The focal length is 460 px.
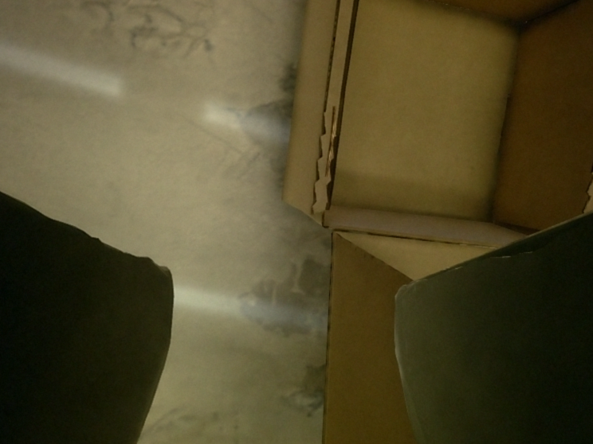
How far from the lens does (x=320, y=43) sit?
0.166m

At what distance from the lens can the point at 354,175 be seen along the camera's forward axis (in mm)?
219

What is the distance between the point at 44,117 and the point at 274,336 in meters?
0.140

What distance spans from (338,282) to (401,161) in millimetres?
95

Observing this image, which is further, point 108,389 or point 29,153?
point 29,153

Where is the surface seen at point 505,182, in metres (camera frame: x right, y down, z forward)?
(0.103, -0.019, 0.226)

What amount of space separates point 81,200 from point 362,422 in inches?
5.72

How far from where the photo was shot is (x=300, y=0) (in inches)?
8.06

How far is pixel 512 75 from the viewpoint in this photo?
0.229m

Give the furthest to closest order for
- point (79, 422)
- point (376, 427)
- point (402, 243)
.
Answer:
point (402, 243) → point (376, 427) → point (79, 422)

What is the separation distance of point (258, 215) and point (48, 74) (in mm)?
105

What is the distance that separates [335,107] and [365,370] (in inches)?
3.29

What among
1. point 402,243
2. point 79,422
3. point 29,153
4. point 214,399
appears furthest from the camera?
point 214,399

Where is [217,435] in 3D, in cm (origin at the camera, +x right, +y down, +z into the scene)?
(-3.9, 10.4, 22.3)

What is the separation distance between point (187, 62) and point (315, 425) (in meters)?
0.185

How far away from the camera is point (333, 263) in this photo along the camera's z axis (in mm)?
156

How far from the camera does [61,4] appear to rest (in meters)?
0.186

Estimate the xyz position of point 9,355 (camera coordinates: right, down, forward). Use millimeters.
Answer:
(-20, 10, 33)

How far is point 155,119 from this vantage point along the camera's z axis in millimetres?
199

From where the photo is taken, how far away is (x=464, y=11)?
220 millimetres

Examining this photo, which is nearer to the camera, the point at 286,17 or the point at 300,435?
the point at 286,17

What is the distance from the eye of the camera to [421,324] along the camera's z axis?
0.061 meters

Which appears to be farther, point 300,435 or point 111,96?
point 300,435
